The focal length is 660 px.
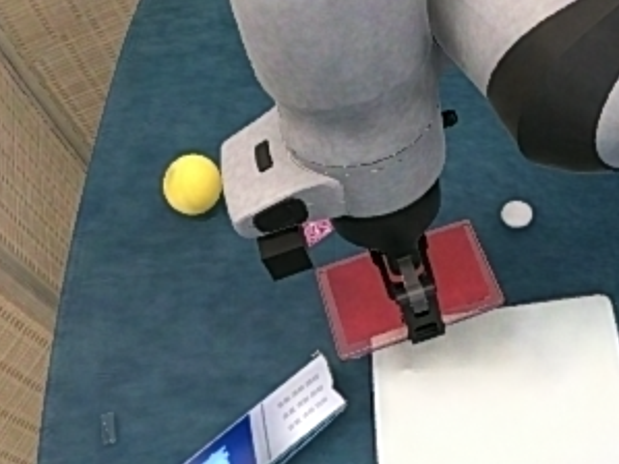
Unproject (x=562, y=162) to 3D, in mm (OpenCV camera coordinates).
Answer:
(104, -30, 261)

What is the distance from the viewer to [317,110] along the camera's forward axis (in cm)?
30.1

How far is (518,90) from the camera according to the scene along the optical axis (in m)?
0.244

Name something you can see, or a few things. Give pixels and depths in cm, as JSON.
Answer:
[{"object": "yellow ball", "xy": [187, 177], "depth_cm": 67.2}]

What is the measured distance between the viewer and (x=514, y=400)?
0.514 m

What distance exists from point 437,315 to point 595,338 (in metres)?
0.193

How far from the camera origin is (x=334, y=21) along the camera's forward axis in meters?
0.259

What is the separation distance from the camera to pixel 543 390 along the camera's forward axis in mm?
512

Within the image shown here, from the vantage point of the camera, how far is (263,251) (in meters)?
0.375

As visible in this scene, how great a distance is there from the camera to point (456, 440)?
1.675ft

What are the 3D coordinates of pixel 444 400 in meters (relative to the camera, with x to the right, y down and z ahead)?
(0.110, 0.140, 0.532)

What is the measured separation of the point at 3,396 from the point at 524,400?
33.42 inches

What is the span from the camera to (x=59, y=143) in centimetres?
135.3
